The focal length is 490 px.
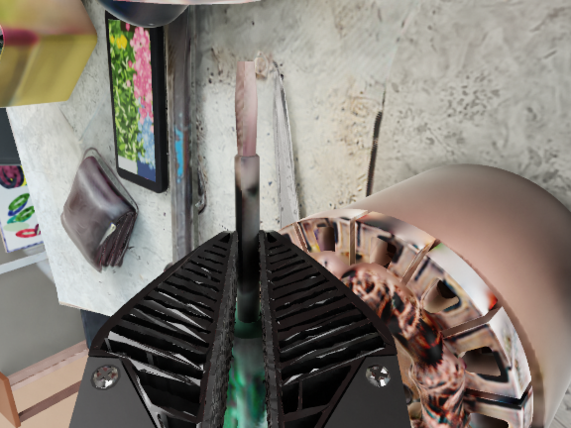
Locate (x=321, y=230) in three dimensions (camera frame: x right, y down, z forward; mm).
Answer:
(15, 7, 209)

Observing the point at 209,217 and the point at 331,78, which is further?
the point at 209,217

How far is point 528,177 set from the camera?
0.862 ft

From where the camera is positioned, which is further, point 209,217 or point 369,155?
point 209,217

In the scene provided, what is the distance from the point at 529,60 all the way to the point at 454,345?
0.155 meters

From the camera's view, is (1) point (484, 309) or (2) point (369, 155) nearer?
(1) point (484, 309)

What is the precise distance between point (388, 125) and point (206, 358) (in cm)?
23.8

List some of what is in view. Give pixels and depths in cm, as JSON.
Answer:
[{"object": "smartphone", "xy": [134, 150], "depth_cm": 47.7}, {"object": "long metal rod", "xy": [180, 49], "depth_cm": 38.9}, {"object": "motor core", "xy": [501, 207], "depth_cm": 22.3}, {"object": "brown leather wallet", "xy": [105, 225], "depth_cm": 52.4}]

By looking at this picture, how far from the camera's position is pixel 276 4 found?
337 millimetres

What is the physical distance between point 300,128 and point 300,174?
0.113 ft

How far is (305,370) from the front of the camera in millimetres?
101

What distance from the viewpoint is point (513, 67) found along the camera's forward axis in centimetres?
25.4

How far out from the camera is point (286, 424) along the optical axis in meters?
0.090

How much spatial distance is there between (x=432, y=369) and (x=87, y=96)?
48.2cm

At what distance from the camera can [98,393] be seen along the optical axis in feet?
0.299

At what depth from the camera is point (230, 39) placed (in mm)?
372

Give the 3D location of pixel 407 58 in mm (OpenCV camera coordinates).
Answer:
(71, -90, 288)

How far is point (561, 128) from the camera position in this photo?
247 millimetres
